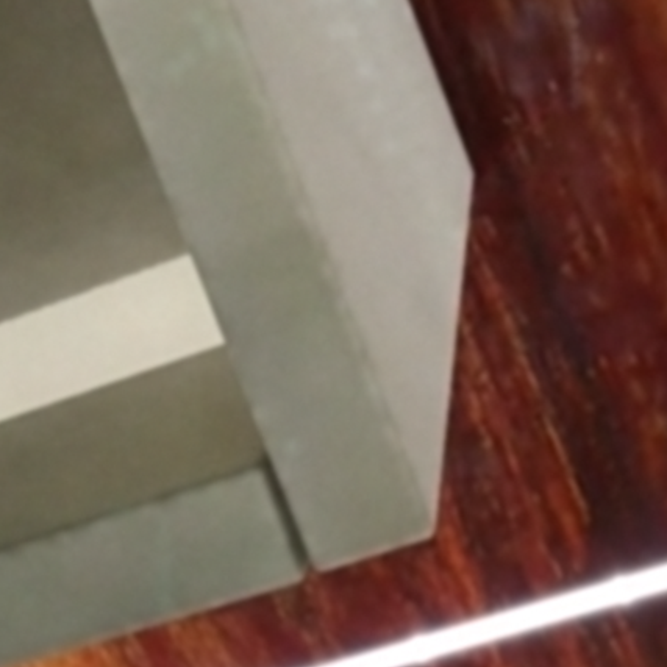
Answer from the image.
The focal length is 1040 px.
- estimated 3D distance, the spot at pixel [597, 139] to the spot at pixel [356, 461]: 0.389 metres
- estimated 3D distance, the spot at pixel [138, 500] to the spot at pixel [336, 13]: 0.094 metres
- the spot at pixel [138, 500] range from camera: 0.103 metres
- Distance (the spot at pixel [652, 385], the spot at pixel [125, 250]): 0.323 metres
